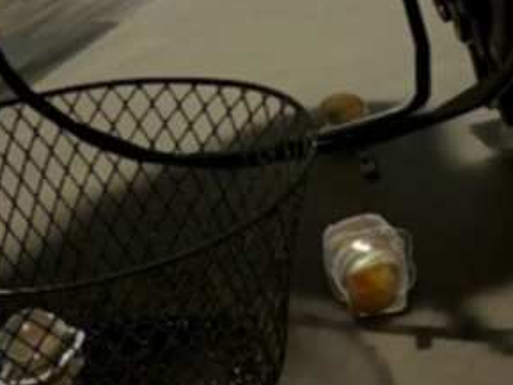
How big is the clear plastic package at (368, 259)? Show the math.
Physical size ≈ 4.3 cm
Endpoints: (363, 215), (375, 313)
Apparent size = sqrt((375 - 363)^2 + (313 - 215)^2) = 99 px
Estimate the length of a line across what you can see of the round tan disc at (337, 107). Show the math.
Physical size ≈ 2.3 cm
Endpoints: (319, 107), (363, 107)
Apparent size = 363 - 319 = 44 px
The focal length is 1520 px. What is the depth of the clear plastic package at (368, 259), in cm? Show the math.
Depth = focal length * physical size / apparent size = 1520 * 4.3 / 99 = 66.0 cm
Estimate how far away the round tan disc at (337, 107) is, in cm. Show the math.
Depth = focal length * physical size / apparent size = 1520 * 2.3 / 44 = 79.5 cm
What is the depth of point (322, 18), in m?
1.011
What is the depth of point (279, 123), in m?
0.861
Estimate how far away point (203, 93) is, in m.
0.921
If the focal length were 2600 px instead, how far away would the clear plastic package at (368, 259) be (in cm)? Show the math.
Depth = focal length * physical size / apparent size = 2600 * 4.3 / 99 = 112.9 cm
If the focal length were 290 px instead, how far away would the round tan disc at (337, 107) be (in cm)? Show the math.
Depth = focal length * physical size / apparent size = 290 * 2.3 / 44 = 15.2 cm
